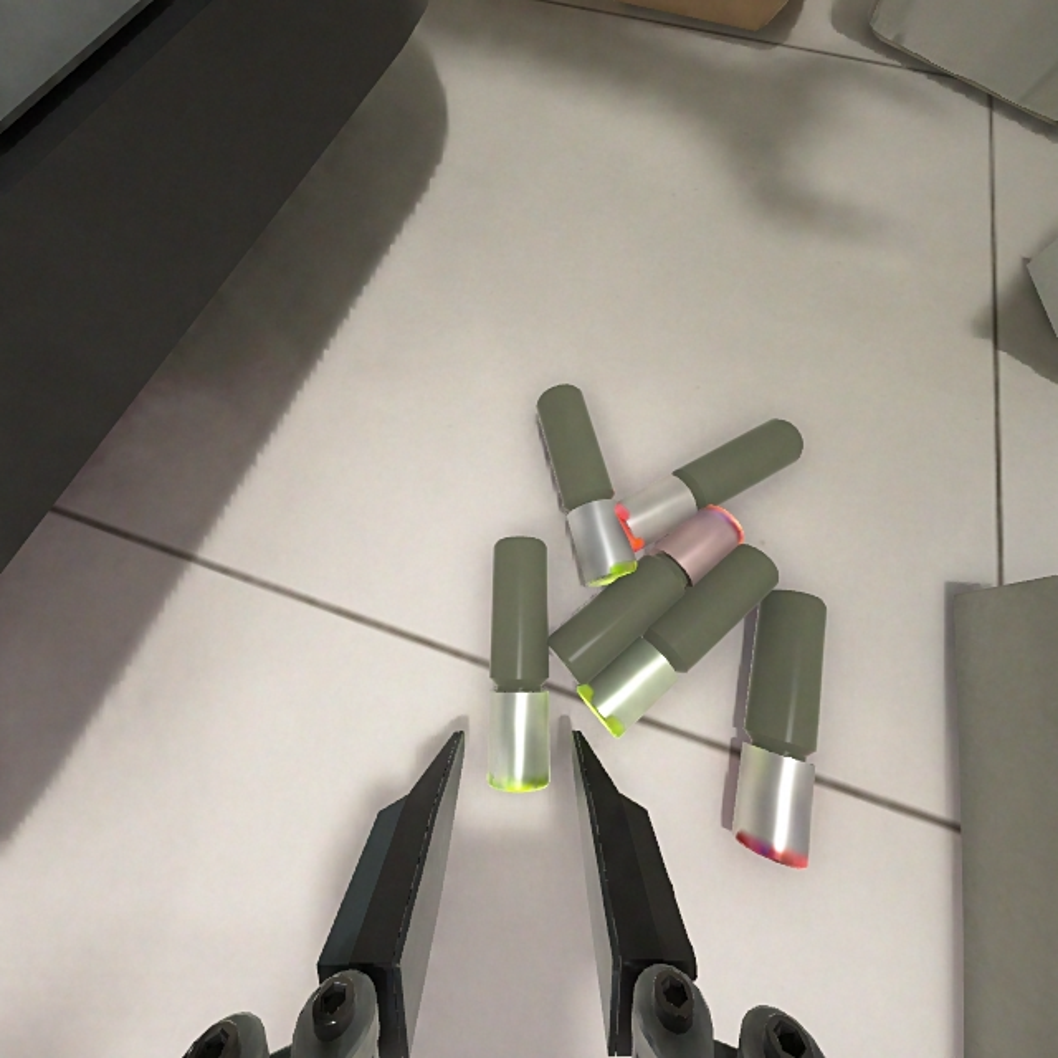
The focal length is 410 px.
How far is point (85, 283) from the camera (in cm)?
9.5
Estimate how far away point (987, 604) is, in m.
0.14
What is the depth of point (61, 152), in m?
0.09
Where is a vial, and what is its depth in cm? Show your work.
Position in the image: (528, 718)
Edge pixels: (519, 535), (519, 791)
Apparent size = 791 - 535 = 256 px
True size ≈ 7.7 cm
Distance from the camera = focal length * true size / apparent size = 410 * 7.7 / 256 = 12.3 cm
